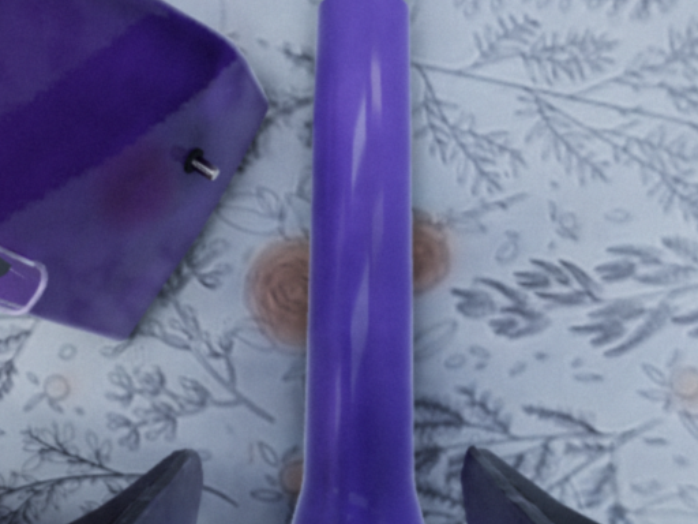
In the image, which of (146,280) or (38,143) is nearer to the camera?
(38,143)

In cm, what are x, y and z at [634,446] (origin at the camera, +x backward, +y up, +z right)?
(-21.9, -6.4, 9.8)

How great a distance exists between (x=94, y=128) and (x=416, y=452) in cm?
15.0

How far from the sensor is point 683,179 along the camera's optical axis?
0.720 feet

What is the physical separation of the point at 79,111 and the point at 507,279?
0.484ft

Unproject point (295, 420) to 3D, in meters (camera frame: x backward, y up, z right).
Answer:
(-0.228, -0.057, -0.019)

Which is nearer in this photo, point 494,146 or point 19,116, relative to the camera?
point 19,116

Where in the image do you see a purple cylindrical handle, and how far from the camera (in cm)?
(376,359), 18.8 cm

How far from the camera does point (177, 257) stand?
221 mm

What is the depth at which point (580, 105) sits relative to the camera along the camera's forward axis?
0.729 ft

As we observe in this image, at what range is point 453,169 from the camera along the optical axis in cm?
22.5

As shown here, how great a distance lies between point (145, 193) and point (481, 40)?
12.9 centimetres

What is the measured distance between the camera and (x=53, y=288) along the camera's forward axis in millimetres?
166

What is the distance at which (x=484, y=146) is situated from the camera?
0.224 m

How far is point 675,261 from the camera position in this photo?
8.63 inches

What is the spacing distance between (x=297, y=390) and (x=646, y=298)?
0.413ft

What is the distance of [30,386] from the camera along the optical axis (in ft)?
0.770

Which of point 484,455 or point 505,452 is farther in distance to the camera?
point 505,452
